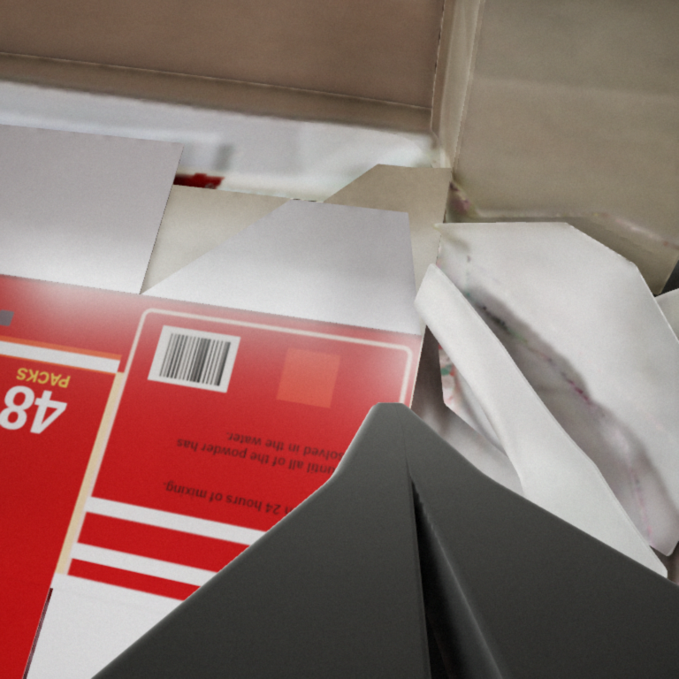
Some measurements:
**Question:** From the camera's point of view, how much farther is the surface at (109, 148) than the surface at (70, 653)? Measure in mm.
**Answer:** 59

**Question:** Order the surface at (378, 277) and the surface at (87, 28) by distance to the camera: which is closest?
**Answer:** surface at (378, 277)

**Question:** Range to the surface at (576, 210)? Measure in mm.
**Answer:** 248

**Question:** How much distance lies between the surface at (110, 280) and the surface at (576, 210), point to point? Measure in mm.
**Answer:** 147

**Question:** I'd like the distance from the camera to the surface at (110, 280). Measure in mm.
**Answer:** 260

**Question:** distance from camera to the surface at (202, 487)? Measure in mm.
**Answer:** 232

